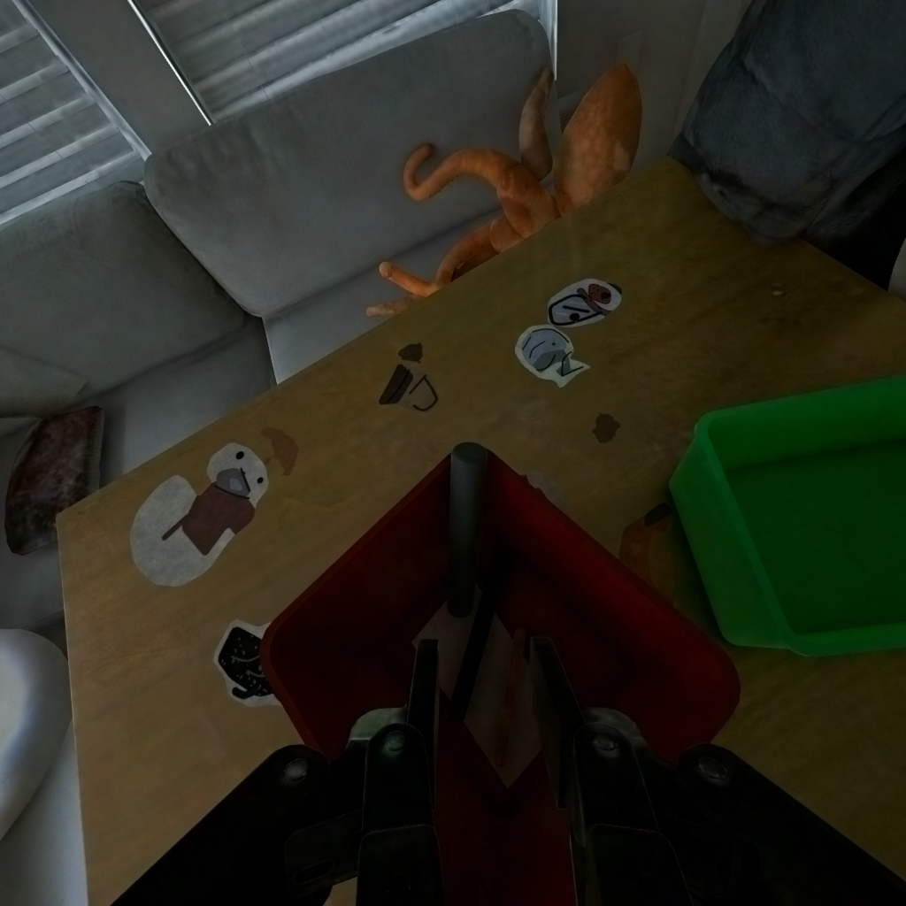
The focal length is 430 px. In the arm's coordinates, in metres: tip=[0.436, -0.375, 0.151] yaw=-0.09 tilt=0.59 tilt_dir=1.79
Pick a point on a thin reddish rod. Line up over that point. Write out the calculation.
Thin reddish rod: pixel (502, 740)
Where the gripper would land: (511, 658)
Gap right in the image ≈ -0.007 m
Gap up in the image ≈ -0.038 m
Image right, in the arm's axes = (cos(yaw), sin(yaw)) = (cos(-0.09), sin(-0.09)) = (0.996, -0.090)
Image up, in the arm's axes = (-sin(yaw), cos(yaw)) = (0.090, 0.996)
Move = gap right · image right + gap up · image up = -0.007 · (0.996, -0.090) + (-0.038) · (0.090, 0.996) = (-0.010, -0.037) m
Target = tip + move = (0.436, -0.375) + (-0.010, -0.037) = (0.426, -0.412) m
Distance to move = √((-0.010)² + (-0.037)²) = 0.038 m
Lined up to begin with (within 0.02 m)? 0.038 ≥ 0.02, so no
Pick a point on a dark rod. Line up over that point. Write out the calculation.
Dark rod: pixel (467, 688)
Where the gripper would land: (511, 658)
Gap right in the image ≈ -0.024 m
Gap up in the image ≈ -0.014 m
Image right, in the arm's axes = (cos(yaw), sin(yaw)) = (cos(-0.09), sin(-0.09)) = (0.996, -0.090)
Image up, in the arm's axes = (-sin(yaw), cos(yaw)) = (0.090, 0.996)
Move = gap right · image right + gap up · image up = -0.024 · (0.996, -0.090) + (-0.014) · (0.090, 0.996) = (-0.025, -0.012) m
Target = tip + move = (0.436, -0.375) + (-0.025, -0.012) = (0.411, -0.387) m
Distance to move = √((-0.025)² + (-0.012)²) = 0.028 m
Lined up to begin with (within 0.02 m)? 0.028 ≥ 0.02, so no
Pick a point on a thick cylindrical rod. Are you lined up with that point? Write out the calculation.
Thick cylindrical rod: pixel (459, 541)
Where the gripper would land: (511, 658)
Gap right in the image ≈ -0.018 m
Gap up in the image ≈ 0.052 m
Image right, in the arm's axes = (cos(yaw), sin(yaw)) = (cos(-0.09), sin(-0.09)) = (0.996, -0.090)
Image up, in the arm's axes = (-sin(yaw), cos(yaw)) = (0.090, 0.996)
Move = gap right · image right + gap up · image up = -0.018 · (0.996, -0.090) + 0.052 · (0.090, 0.996) = (-0.013, 0.053) m
Target = tip + move = (0.436, -0.375) + (-0.013, 0.053) = (0.423, -0.322) m
Distance to move = √((-0.013)² + 0.053²) = 0.055 m
Lined up (within 0.02 m)? 0.055 ≥ 0.02, so no
